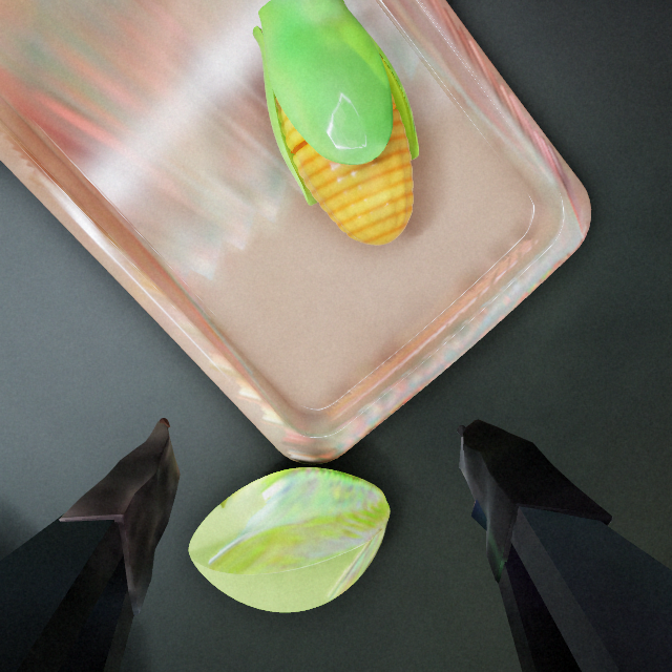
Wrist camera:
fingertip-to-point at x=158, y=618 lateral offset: Left by 6.8cm.
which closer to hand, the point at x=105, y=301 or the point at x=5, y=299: The point at x=105, y=301.
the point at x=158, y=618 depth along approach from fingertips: 3.3cm.
